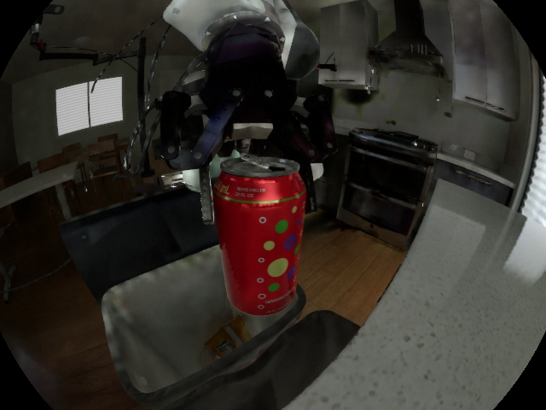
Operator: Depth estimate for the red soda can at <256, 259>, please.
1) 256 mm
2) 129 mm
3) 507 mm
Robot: 2) 129 mm
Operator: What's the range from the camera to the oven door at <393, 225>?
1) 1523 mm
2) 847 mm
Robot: 1) 1523 mm
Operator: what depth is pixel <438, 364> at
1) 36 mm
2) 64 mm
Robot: 2) 64 mm
